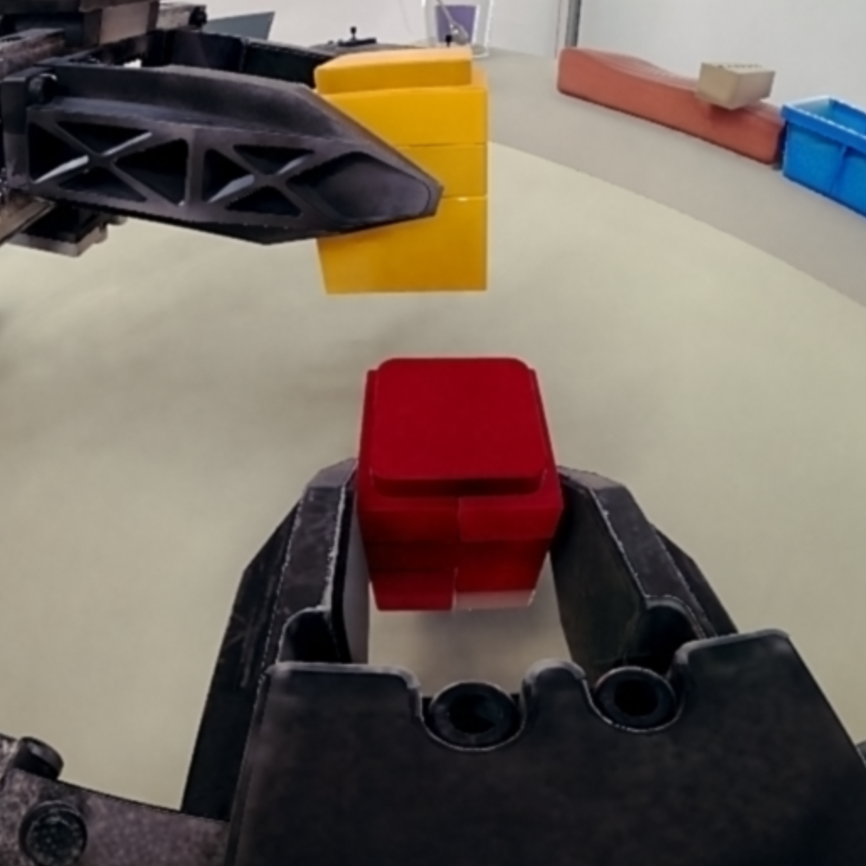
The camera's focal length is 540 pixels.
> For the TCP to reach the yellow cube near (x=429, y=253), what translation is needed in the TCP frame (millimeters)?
left by 3, up by 45, forward by 5
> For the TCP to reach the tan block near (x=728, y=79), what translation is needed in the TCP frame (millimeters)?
right by 229, up by 152, forward by 299
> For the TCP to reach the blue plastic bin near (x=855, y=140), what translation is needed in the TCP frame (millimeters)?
right by 304, up by 117, forward by 231
